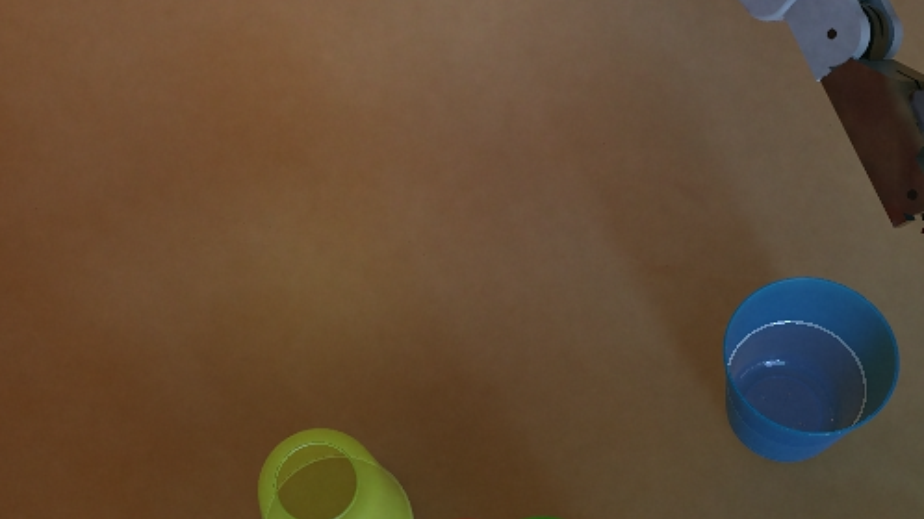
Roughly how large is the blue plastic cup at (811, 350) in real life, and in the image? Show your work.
Real span ≈ 8.8 cm
Opposite edges: (811, 278), (811, 457)
Span in the image = 457 − 278 = 179 px
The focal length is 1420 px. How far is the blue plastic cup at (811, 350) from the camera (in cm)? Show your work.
Depth = focal length × real span / span in the image = 1420 × 8.8 / 179 = 69.8 cm
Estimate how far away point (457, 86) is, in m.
0.838
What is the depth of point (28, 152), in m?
0.857
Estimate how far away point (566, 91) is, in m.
0.827
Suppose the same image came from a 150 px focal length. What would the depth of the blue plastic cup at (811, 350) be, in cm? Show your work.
Depth = focal length × real span / span in the image = 150 × 8.8 / 179 = 7.4 cm
